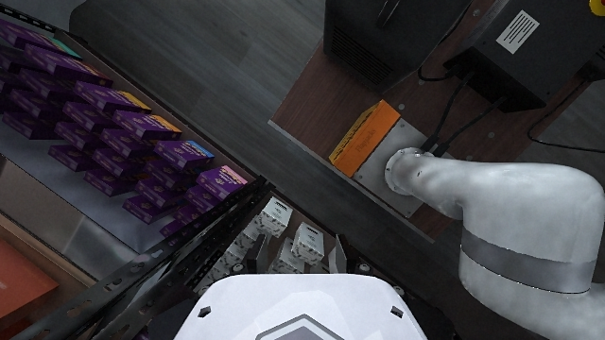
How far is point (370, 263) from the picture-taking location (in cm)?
92.4

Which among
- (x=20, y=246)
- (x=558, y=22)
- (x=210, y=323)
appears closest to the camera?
(x=210, y=323)

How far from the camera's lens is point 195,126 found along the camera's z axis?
0.945 m

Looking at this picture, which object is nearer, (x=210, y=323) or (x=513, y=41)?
(x=210, y=323)

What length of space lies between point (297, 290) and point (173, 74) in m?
1.190

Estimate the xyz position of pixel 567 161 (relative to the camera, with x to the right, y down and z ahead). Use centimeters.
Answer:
(122.3, -4.1, 81.7)

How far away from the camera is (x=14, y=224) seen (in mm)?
241

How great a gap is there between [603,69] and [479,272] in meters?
0.588

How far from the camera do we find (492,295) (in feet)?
0.660

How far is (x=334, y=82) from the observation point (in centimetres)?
47.3

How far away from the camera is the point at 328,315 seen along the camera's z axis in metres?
0.073

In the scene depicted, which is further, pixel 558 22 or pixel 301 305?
pixel 558 22

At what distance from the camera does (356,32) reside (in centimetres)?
30.1

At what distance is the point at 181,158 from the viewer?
683 millimetres

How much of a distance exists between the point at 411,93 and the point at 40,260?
74.6 centimetres

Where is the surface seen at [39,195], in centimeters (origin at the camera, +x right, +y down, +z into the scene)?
(-42.2, 4.0, 28.4)

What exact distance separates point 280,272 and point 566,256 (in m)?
0.765
